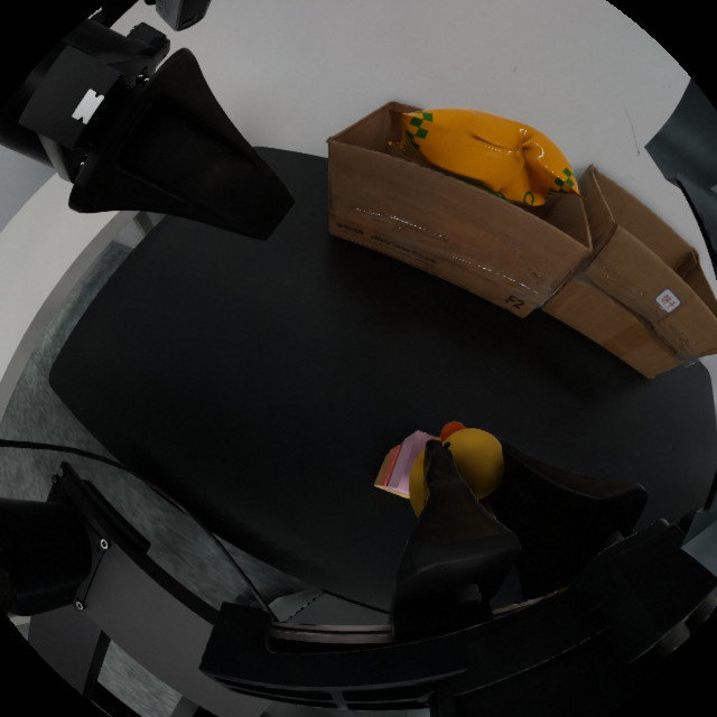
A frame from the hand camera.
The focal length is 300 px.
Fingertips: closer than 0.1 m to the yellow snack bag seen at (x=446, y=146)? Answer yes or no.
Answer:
No
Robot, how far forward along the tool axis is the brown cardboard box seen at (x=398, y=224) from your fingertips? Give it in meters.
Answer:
0.256
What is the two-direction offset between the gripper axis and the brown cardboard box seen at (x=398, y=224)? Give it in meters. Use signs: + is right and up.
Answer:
0.003, 0.136
